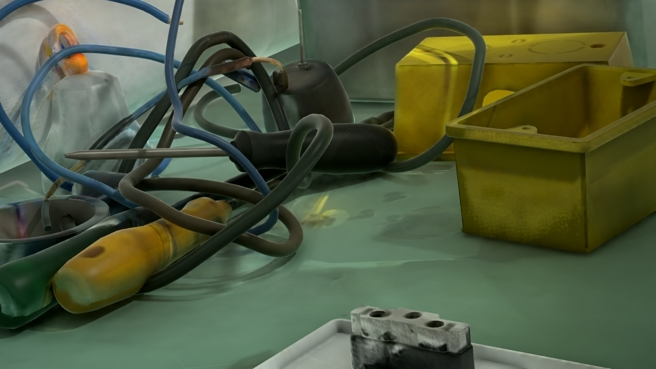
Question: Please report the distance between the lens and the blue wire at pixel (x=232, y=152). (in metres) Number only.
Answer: 0.641

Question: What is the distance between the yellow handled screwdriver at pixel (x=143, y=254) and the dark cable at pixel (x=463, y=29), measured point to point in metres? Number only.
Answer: 0.214

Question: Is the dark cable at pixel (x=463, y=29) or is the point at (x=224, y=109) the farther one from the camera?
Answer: point at (x=224, y=109)

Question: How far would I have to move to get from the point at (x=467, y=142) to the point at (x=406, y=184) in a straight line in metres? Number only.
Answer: 0.090

